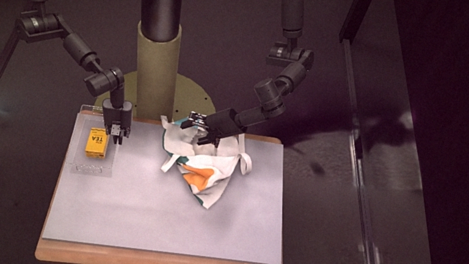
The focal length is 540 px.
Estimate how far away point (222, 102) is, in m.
3.030
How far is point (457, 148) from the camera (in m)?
2.588
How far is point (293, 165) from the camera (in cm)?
285.2
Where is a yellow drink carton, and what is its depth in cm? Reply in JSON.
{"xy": [98, 135], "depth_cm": 193.1}
